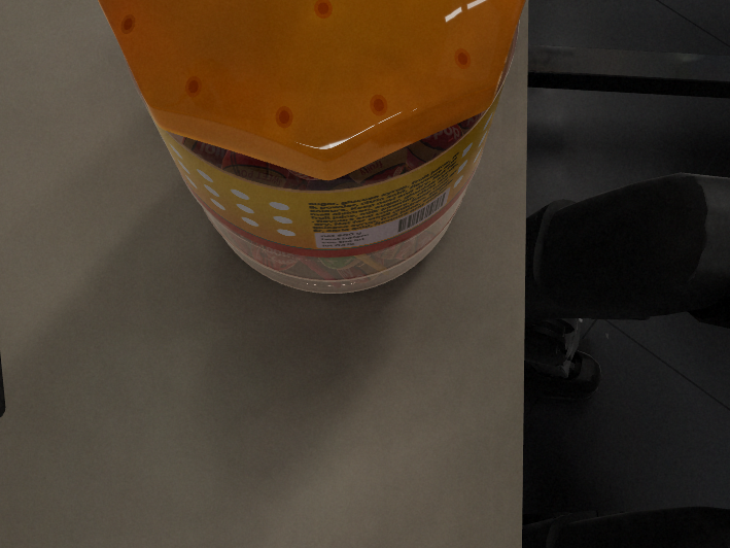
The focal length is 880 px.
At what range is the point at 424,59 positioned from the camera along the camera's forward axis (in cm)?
26.5

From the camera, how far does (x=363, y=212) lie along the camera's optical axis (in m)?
0.33

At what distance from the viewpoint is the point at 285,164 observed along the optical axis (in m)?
0.28

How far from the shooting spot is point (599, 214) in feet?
2.11

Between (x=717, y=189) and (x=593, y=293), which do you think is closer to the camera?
(x=717, y=189)

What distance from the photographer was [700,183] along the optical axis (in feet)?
1.89

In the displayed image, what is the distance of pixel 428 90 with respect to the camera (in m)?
0.27

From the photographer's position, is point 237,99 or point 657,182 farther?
point 657,182

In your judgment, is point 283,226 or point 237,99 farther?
point 283,226

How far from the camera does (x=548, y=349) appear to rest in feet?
2.89

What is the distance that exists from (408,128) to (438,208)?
97 millimetres

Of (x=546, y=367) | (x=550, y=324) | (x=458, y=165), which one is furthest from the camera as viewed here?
(x=546, y=367)

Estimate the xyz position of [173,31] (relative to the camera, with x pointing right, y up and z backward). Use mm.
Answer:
(-58, 73, -266)

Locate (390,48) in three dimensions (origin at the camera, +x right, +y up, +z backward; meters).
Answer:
(0.008, 0.067, -0.262)

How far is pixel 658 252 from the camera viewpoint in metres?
0.59

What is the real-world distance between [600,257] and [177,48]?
1.422ft

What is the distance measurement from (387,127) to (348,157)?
0.051ft

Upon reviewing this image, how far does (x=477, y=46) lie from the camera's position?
0.27 metres

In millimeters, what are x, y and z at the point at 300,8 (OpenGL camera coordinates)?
(-19, 78, -257)

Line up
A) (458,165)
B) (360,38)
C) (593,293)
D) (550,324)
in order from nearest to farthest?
(360,38), (458,165), (593,293), (550,324)

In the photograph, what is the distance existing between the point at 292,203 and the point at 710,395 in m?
1.08

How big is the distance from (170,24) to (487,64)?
98 millimetres

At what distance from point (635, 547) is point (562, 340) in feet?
1.10
